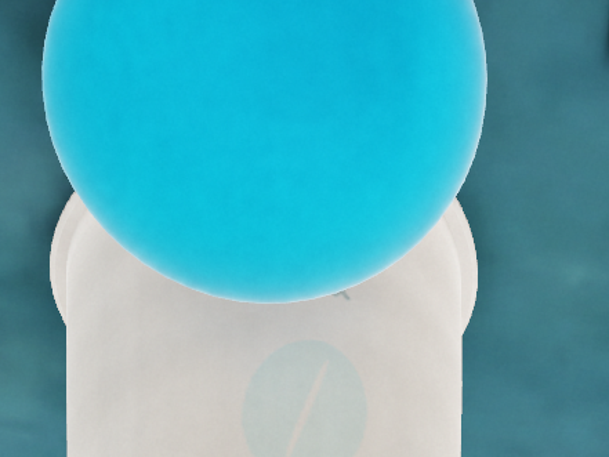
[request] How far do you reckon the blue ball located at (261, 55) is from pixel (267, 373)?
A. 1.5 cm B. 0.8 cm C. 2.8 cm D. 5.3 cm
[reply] D
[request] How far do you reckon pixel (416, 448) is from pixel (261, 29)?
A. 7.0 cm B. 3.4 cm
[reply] A
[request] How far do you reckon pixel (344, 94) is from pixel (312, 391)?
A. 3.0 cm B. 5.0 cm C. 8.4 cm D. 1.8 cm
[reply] B
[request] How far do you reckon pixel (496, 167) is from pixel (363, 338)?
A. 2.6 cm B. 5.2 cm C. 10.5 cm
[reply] B
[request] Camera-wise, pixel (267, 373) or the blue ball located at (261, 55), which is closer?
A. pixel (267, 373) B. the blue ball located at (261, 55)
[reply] B
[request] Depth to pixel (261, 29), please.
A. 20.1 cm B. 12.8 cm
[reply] A
